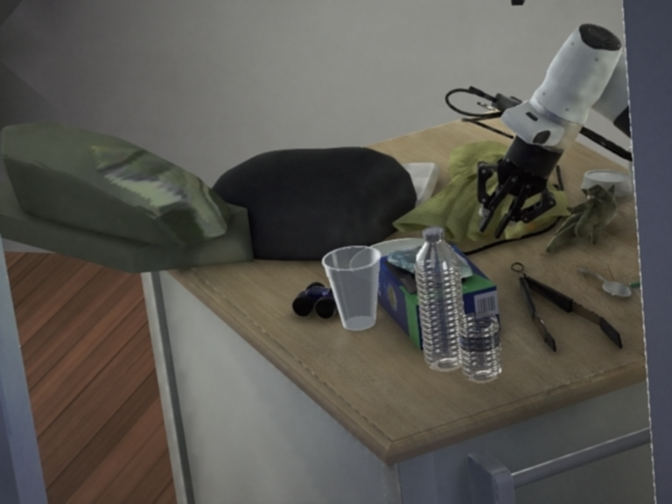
The direct distance between the plastic cup at 353,288 and the small clear container at 485,335 works out to 28cm.
The direct distance between the plastic water bottle at 437,290 and point 353,488 works out to 35cm.
The direct distance between point 633,368 and the metal spoon at 619,290 works out to 25cm.
The direct distance between point 201,438 and point 465,170 works out to 67cm.
The direct distance between point 73,255 and point 248,438 works out to 42cm.
The camera is separated from the small clear container at 485,335 by 336cm.
The camera sees the plastic cup at 353,288 at a depth of 356cm.
From the lens, the metal spoon at 619,290 is about 362cm away.
